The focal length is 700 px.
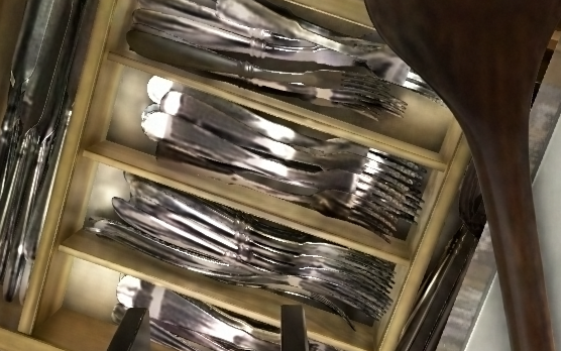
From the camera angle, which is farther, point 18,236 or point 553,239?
point 18,236

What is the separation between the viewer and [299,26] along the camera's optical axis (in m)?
0.429

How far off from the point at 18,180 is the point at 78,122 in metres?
0.076

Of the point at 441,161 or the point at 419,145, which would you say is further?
the point at 419,145

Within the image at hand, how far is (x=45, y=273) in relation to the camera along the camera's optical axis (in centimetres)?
45.7

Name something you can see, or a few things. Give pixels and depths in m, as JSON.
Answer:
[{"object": "fork", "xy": [347, 182], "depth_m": 0.456}, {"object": "metal cutlery", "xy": [136, 37], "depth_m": 0.450}, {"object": "wooden spoon", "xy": [458, 5], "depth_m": 0.260}]

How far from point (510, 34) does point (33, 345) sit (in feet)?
1.196

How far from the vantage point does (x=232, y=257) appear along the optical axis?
0.456m

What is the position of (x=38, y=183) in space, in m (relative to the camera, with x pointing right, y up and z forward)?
(-0.168, -0.005, 0.482)

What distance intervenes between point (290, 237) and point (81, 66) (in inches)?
6.96

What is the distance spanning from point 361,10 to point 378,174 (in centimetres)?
10.9

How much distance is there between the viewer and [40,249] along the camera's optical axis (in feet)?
1.488

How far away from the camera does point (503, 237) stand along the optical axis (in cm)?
26.9

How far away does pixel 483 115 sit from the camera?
0.261 m

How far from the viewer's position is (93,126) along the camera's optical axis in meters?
0.451

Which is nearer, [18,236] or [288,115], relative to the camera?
[288,115]

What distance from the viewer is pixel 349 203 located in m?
0.458

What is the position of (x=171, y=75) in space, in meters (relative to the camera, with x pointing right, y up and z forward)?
(-0.068, 0.062, 0.433)
